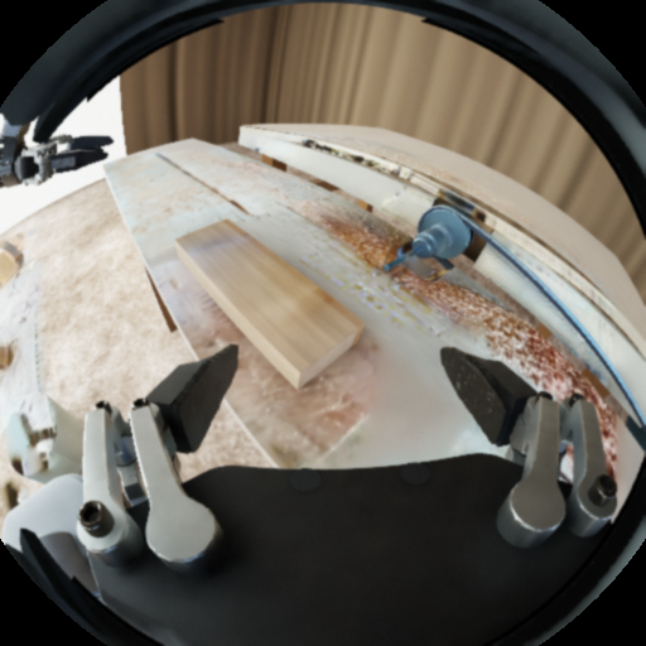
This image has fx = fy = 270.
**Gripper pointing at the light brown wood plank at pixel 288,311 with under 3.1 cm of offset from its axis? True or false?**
false

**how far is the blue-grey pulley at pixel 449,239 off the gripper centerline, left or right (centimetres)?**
19.7 cm right

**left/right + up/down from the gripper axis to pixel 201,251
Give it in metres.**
0.152 m left; 0.046 m up

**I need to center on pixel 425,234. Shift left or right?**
right

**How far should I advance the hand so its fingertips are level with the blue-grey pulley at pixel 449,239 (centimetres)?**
29.9 cm

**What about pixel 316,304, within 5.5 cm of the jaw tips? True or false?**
false

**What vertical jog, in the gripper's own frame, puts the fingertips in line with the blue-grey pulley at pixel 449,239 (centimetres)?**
6.5 cm up

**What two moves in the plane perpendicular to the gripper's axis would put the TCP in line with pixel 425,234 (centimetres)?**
14.3 cm right; 6.9 cm up

